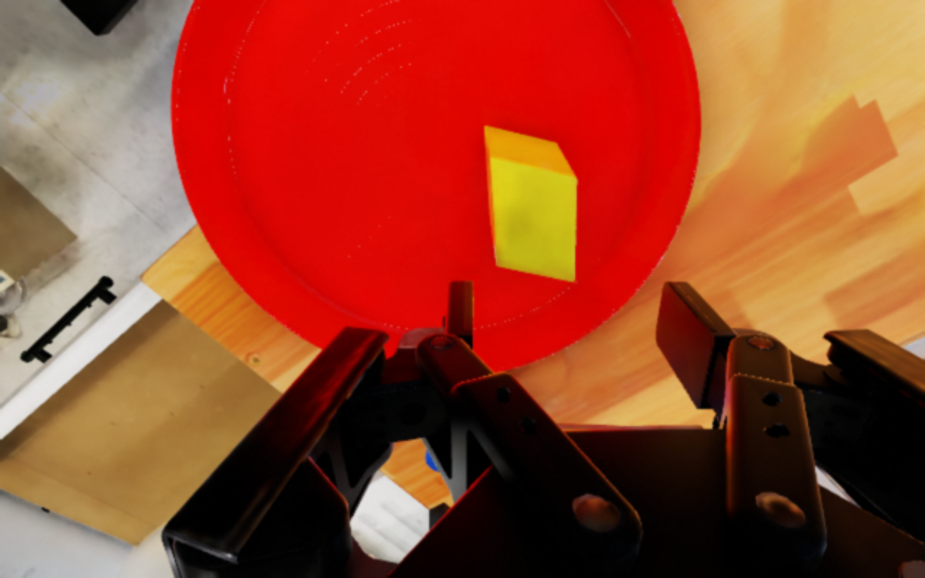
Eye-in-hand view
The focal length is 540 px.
**Question:** Find the depth of the yellow block near (525,205).
**Answer:** 6.9 in

**Question:** How should I move — left/right, up/down — so the gripper aims at the point at (828,10)?
**Answer:** Right 3.6 in, then up 3.4 in

**Question:** How far must the end effector move forward until its tips are level with the point at (383,16)?
**Answer:** 1.8 in

**Question:** Is the gripper to the left of the yellow block near (525,205) in the image? Return a boolean.
**Answer:** False

